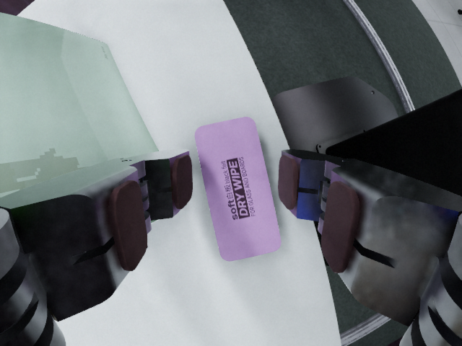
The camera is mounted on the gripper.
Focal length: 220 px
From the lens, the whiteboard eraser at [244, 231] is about 16.1 centimetres away.
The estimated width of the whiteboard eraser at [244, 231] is 4.8 centimetres.
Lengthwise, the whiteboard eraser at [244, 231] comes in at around 10.6 centimetres.
